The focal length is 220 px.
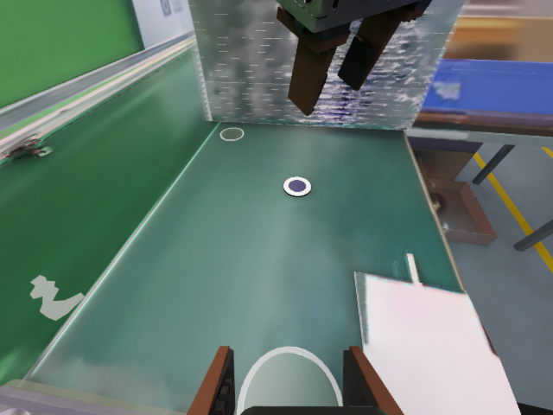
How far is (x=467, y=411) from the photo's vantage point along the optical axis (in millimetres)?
163

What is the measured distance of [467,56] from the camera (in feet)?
2.224

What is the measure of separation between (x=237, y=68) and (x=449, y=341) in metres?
0.473

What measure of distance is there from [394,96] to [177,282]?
45.7 cm

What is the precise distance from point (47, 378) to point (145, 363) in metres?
0.078

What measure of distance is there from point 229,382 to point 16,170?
1.704 ft

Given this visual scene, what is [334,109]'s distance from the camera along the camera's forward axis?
42.3cm

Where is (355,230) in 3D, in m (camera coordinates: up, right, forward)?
(-0.029, 0.101, 0.277)

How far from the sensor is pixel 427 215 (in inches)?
11.49

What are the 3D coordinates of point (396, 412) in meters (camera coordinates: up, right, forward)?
(-0.062, 0.036, 0.065)

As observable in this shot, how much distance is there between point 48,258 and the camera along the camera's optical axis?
253 mm

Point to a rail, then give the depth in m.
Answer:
[96,98], 0.510 m

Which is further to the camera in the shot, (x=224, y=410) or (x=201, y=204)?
(x=201, y=204)

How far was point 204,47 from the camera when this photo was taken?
1.216 ft

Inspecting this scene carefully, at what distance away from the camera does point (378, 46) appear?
7.02 inches

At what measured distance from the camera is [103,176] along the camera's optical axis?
35.0 cm

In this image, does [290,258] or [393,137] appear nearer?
[290,258]

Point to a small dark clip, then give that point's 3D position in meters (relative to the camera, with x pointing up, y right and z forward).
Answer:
(21, 148), at (0.104, -0.449, 0.381)

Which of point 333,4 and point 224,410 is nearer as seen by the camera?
point 224,410
